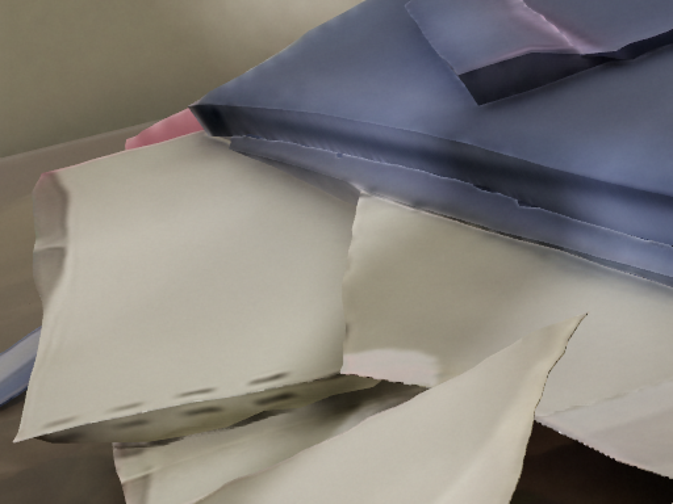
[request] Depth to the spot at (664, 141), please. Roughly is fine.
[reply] 53 cm
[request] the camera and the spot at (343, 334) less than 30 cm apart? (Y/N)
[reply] N
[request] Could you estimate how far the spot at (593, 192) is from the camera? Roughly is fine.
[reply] 53 cm
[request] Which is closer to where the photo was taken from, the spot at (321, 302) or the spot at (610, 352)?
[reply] The spot at (610, 352)
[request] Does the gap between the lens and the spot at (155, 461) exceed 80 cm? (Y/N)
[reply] N
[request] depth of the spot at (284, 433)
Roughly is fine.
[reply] 55 cm
